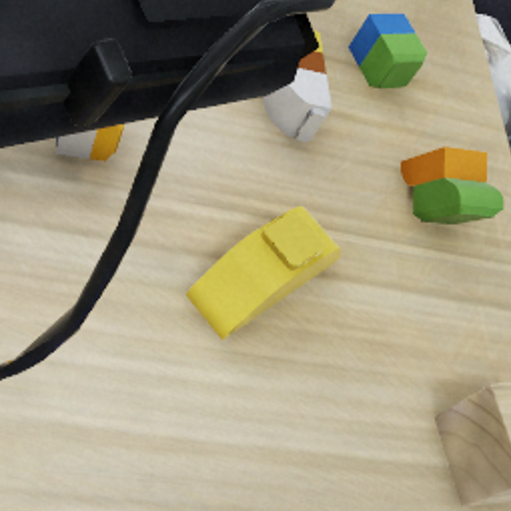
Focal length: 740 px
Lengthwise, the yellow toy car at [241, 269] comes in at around 8.2 centimetres.
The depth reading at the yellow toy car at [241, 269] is 38.1 centimetres.
